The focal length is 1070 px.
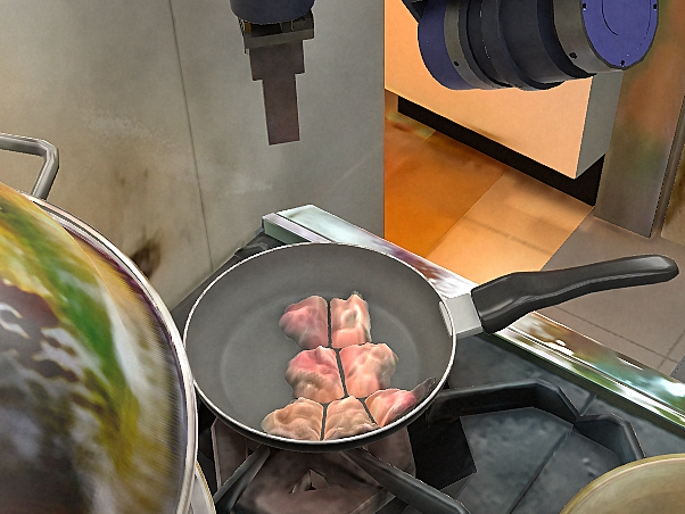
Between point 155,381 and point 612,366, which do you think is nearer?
point 155,381

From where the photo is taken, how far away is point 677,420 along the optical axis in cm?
73.2

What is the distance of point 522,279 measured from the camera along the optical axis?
72.0cm

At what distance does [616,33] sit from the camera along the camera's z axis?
2.120 feet

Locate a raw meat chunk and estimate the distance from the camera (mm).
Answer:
(310, 334), 749 mm

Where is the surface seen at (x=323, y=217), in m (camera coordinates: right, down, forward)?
(-0.016, -0.033, 0.919)

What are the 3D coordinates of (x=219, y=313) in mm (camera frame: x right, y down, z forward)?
(-88, 40, 755)

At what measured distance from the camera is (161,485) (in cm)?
35.3

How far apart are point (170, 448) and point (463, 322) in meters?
0.381

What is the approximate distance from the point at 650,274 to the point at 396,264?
0.572 ft

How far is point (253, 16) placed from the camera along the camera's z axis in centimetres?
55.4

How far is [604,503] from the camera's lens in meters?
0.610

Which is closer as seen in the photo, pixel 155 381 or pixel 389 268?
pixel 155 381

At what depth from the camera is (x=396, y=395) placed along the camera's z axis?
0.699m

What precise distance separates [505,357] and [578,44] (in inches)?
9.62

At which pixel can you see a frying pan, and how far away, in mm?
[230,348], 750 mm

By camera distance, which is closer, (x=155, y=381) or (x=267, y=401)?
(x=155, y=381)

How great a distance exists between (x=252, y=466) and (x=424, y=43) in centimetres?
30.6

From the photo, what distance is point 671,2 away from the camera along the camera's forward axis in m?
1.807
